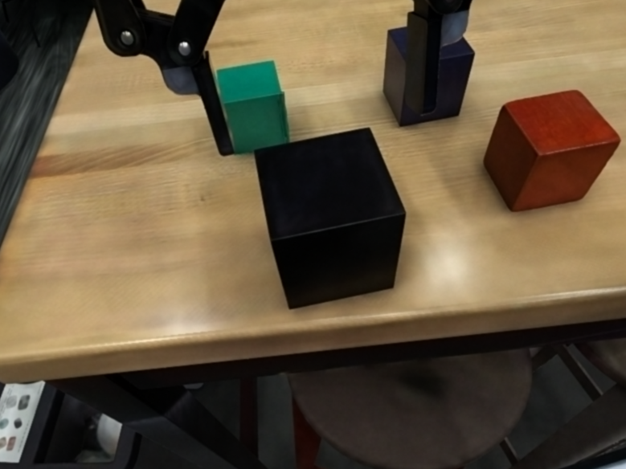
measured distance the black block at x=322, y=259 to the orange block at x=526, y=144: 143 mm
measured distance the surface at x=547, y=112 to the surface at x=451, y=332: 146 mm
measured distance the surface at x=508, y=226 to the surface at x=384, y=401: 312 mm
